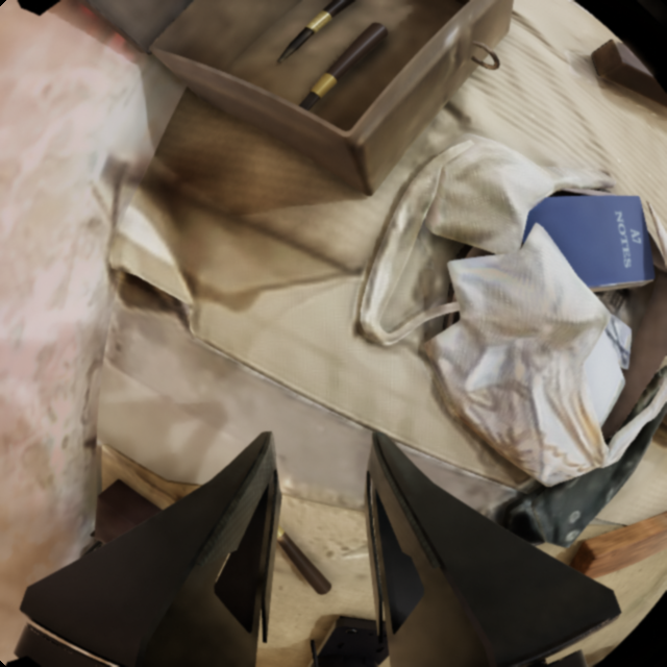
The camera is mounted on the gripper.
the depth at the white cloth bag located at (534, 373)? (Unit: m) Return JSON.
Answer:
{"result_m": 0.141}
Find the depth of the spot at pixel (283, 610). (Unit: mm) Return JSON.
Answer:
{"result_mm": 225}
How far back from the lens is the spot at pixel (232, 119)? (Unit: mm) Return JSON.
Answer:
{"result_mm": 165}
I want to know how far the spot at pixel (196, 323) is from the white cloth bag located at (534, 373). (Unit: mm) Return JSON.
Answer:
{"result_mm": 192}
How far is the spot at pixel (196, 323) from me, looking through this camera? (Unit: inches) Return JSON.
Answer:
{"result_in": 7.2}
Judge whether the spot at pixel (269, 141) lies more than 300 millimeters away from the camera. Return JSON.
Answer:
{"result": false}
